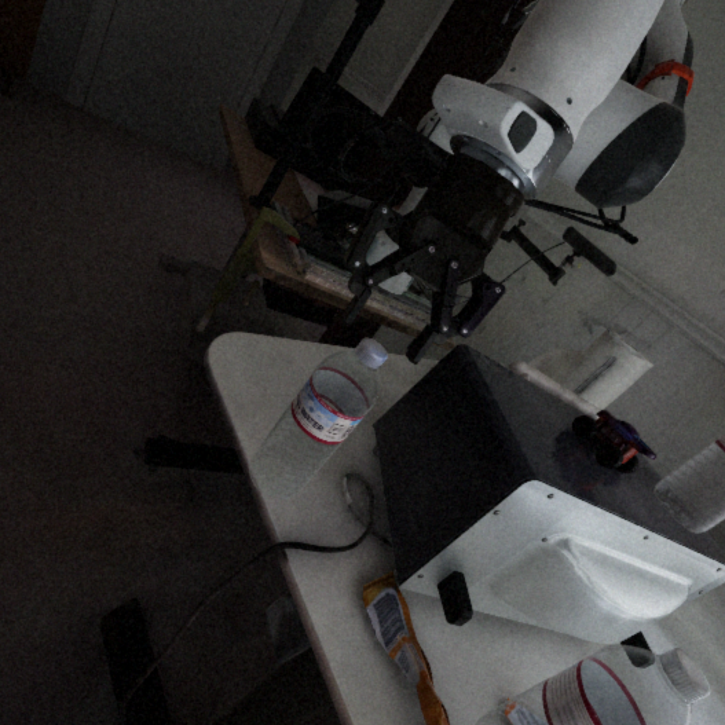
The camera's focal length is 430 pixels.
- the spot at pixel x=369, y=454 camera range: 60 cm.
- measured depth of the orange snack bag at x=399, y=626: 40 cm.
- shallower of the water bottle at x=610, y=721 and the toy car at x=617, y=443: The water bottle.
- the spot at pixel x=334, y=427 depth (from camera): 39 cm.
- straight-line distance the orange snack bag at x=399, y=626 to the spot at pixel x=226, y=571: 90 cm.
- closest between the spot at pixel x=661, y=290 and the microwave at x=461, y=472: The microwave at x=461, y=472.
